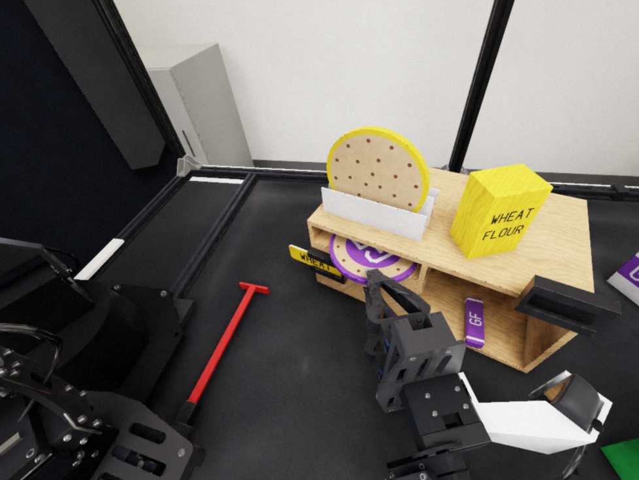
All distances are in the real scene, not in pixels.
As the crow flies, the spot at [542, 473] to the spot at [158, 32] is 2135 millimetres.
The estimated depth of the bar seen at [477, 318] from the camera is 343 millimetres.
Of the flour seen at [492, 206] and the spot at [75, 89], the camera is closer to the flour seen at [492, 206].
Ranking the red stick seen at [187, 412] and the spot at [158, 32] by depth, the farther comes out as the spot at [158, 32].
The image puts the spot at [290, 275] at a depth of 440 millimetres.
